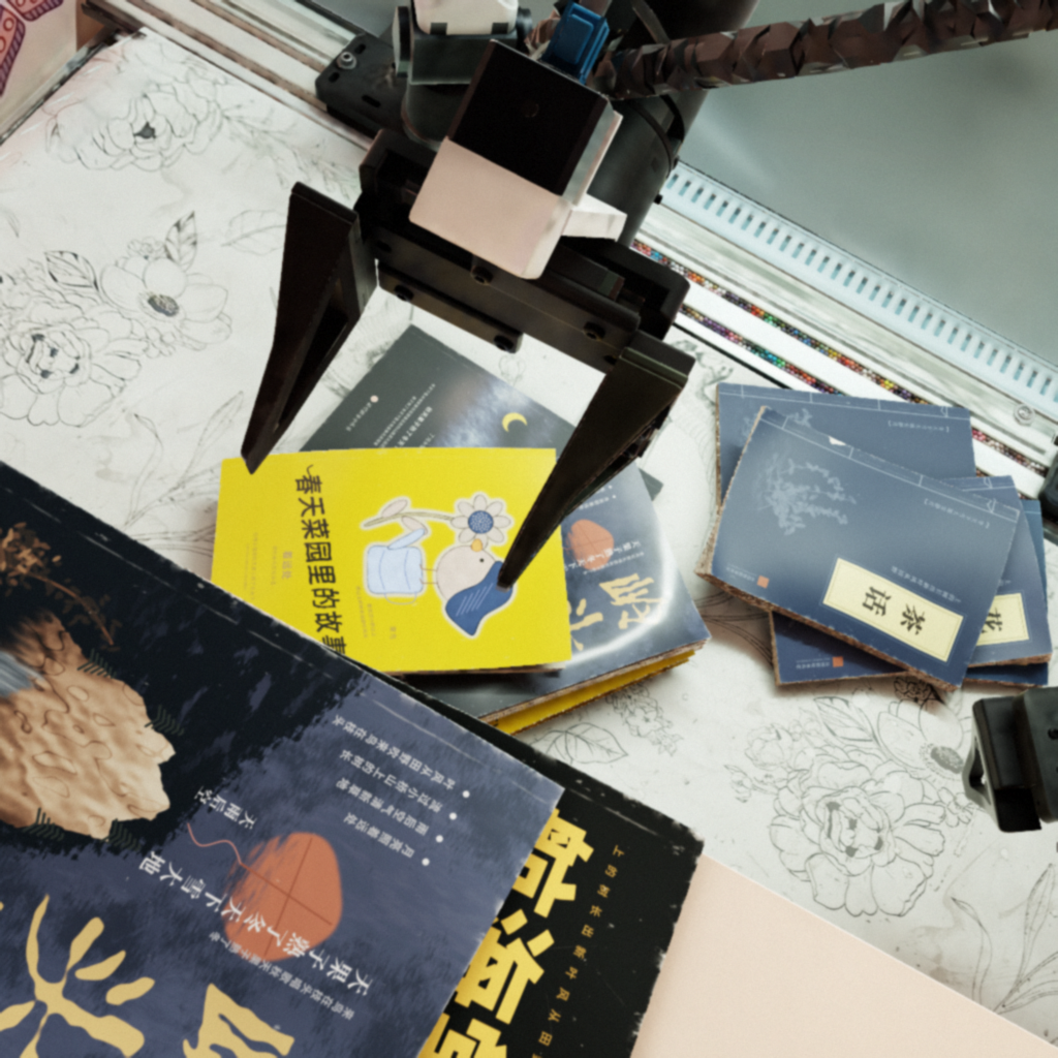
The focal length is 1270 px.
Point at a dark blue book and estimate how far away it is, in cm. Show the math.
Pixel: (799, 541)
Edge pixels: (725, 494), (991, 604)
Size in pixels = sqrt((991 - 725)^2 + (604 - 494)^2) = 288 px
Physical size ≈ 18.5 cm
Depth = focal length * physical size / size in pixels = 1270 * 18.5 / 288 = 81.6 cm
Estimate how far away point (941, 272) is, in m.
0.968
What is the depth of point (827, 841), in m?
0.787
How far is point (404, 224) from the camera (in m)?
0.412
